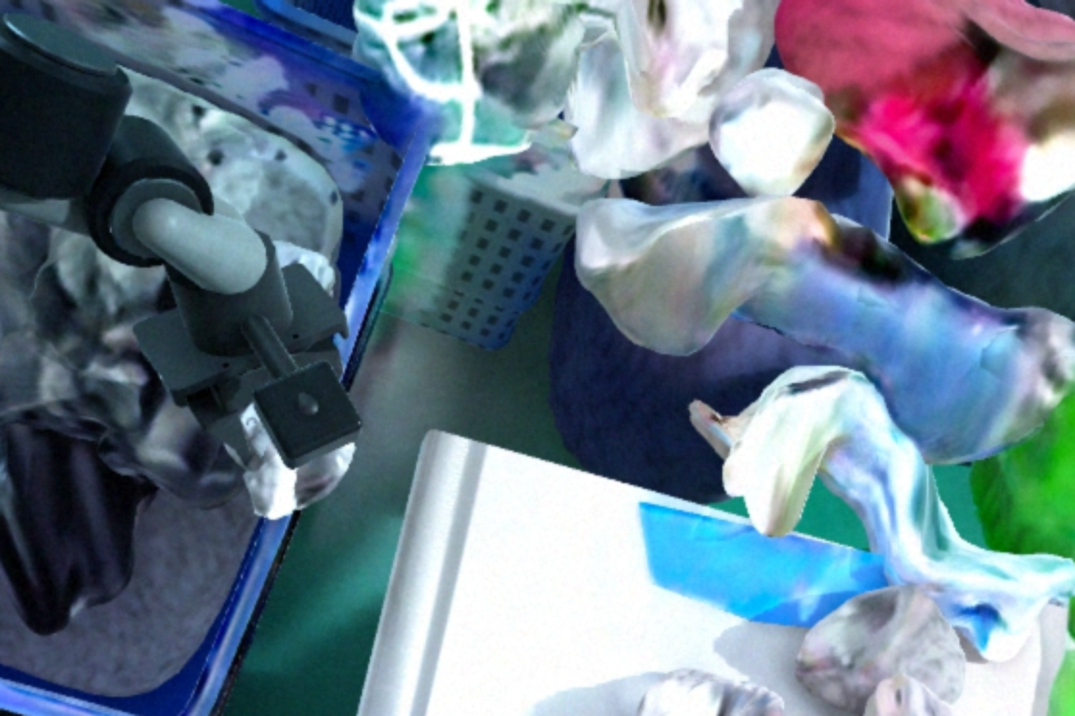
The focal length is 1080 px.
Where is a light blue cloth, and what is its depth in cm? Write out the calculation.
Location: (833, 426)
Opposite edges: (753, 402), (1024, 643)
Apparent span = sqrt((1024 - 753)^2 + (643 - 402)^2) = 363 px
True span: about 26.8 cm
Depth = focal length * true span / apparent span = 1080 * 26.8 / 363 = 79.7 cm
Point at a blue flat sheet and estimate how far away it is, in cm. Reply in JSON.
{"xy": [706, 555], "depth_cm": 75.9}
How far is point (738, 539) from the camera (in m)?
0.771
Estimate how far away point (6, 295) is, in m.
0.821
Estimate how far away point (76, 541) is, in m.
0.855
